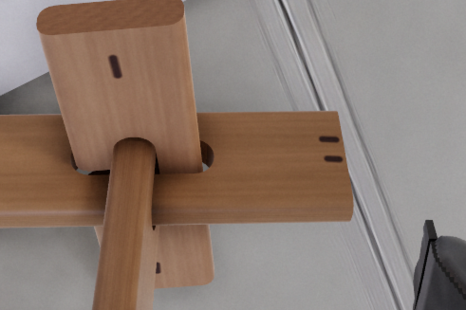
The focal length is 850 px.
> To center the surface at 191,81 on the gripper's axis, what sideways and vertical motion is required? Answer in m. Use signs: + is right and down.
[0.007, 0.015]
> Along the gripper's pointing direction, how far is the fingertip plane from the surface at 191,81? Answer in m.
0.072
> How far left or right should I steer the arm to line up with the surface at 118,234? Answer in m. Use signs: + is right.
-0.007
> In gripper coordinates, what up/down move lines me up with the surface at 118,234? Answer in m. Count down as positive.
0.039
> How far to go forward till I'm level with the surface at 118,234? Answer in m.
0.054
